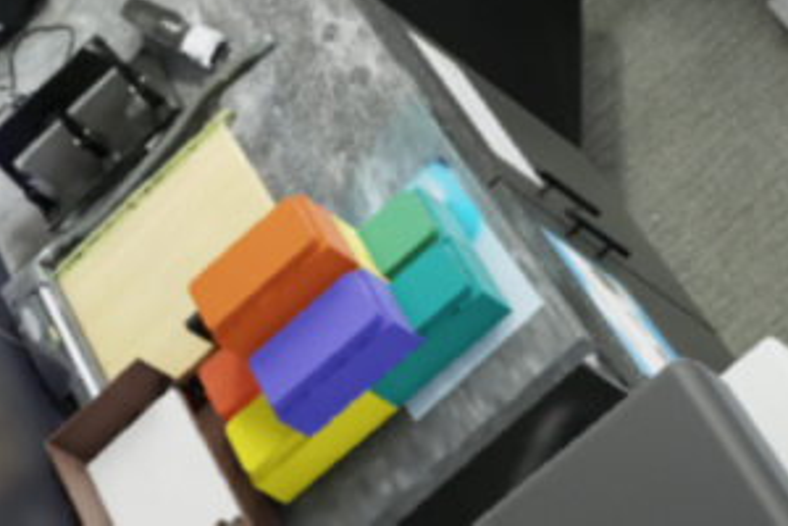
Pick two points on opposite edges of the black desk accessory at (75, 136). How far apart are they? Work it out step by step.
Actual span ≈ 26.2 cm
Edge pixels: (21, 189), (157, 58)
Span in pixels = √((157 - 21)² + (189 - 58)²) = 189 px
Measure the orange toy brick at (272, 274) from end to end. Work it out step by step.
Actual span ≈ 20.0 cm
Edge pixels: (209, 328), (335, 221)
Span in pixels = √((335 - 209)² + (328 - 221)²) = 165 px
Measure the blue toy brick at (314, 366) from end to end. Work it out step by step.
Actual span ≈ 19.1 cm
Edge pixels: (270, 405), (393, 299)
Span in pixels = √((393 - 270)² + (405 - 299)²) = 162 px
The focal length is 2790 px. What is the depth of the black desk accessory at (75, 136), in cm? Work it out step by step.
Distance = focal length × actual span / span in pixels = 2790 × 26.2 / 189 = 386.8 cm
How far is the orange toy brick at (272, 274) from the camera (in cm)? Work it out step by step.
Distance = focal length × actual span / span in pixels = 2790 × 20.0 / 165 = 338.2 cm
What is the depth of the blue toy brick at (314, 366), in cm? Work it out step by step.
Distance = focal length × actual span / span in pixels = 2790 × 19.1 / 162 = 328.9 cm
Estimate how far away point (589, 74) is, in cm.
448.8
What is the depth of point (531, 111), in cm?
420.9
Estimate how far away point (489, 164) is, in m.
3.652
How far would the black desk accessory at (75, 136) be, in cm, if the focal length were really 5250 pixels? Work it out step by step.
Distance = focal length × actual span / span in pixels = 5250 × 26.2 / 189 = 727.8 cm
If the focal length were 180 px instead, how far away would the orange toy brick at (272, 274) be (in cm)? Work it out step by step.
Distance = focal length × actual span / span in pixels = 180 × 20.0 / 165 = 21.8 cm
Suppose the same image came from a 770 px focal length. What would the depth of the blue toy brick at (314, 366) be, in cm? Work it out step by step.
Distance = focal length × actual span / span in pixels = 770 × 19.1 / 162 = 90.8 cm
